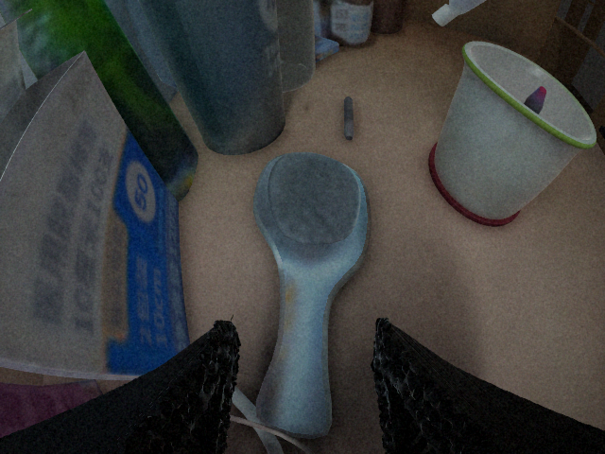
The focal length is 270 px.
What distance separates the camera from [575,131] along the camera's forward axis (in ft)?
0.319

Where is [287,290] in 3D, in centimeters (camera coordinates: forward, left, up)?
(13.5, 0.8, -3.3)

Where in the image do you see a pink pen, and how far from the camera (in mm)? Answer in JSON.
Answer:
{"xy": [531, 102], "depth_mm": 82}

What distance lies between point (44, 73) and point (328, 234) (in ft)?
0.616

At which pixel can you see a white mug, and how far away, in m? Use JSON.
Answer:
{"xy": [492, 133], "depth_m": 0.110}

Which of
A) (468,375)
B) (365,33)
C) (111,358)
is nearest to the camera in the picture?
(468,375)

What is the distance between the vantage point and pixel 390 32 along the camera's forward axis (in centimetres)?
31.2

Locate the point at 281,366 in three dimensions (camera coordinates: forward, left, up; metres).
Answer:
(0.114, 0.010, -0.065)

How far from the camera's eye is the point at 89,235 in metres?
0.073

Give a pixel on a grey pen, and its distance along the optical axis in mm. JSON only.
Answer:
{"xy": [347, 129], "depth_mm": 197}

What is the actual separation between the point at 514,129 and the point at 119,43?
220 mm

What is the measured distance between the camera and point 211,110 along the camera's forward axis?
158 mm

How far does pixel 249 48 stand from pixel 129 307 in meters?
0.143

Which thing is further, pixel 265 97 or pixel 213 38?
pixel 265 97

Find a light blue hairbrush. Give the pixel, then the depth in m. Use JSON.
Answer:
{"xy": [297, 217], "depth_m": 0.148}

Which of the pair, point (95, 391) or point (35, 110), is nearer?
point (35, 110)

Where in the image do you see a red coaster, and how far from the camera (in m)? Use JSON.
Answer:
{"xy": [467, 212], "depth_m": 0.162}

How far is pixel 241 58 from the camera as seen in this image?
12.9 centimetres

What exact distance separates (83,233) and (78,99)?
0.054m

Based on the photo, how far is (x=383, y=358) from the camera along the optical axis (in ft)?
0.232

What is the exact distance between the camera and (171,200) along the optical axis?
0.546ft

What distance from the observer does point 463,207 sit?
0.541ft
